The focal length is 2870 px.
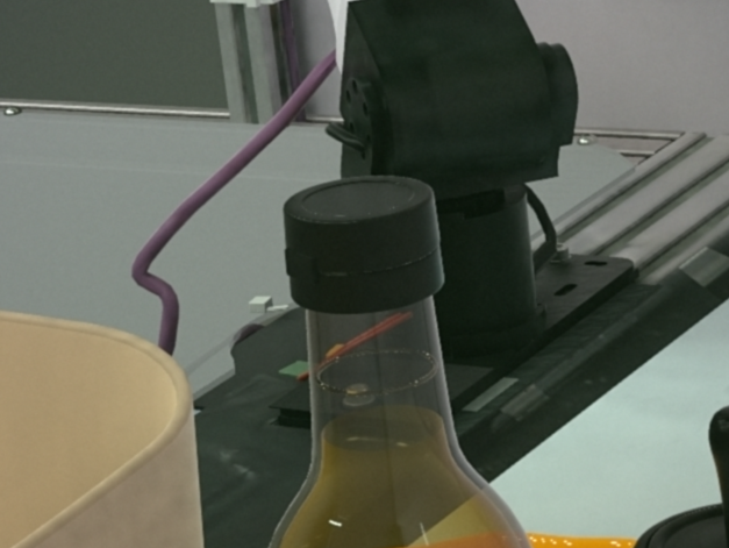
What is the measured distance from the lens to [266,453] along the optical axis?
1.12 m

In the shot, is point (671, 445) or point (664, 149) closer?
point (671, 445)

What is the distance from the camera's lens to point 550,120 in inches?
44.78

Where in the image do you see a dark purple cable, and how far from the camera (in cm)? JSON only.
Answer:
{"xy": [294, 64], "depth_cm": 158.0}

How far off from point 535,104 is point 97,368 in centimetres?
66.5

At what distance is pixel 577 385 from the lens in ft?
3.85

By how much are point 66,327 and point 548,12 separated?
1.04 metres

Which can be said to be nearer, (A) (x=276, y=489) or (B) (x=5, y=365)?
(B) (x=5, y=365)

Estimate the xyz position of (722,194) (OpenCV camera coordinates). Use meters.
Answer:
(0.171, -0.038, 1.372)

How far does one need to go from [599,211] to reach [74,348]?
2.986 feet

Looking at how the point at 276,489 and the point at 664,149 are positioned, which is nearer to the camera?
the point at 276,489

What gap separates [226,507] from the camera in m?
1.07

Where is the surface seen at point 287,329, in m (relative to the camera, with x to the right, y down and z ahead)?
(-0.034, 0.024, 1.256)

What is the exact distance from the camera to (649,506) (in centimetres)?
103.5

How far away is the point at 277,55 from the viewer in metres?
1.59

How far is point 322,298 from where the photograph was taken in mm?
582

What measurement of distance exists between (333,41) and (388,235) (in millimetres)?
1009

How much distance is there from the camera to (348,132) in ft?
3.83
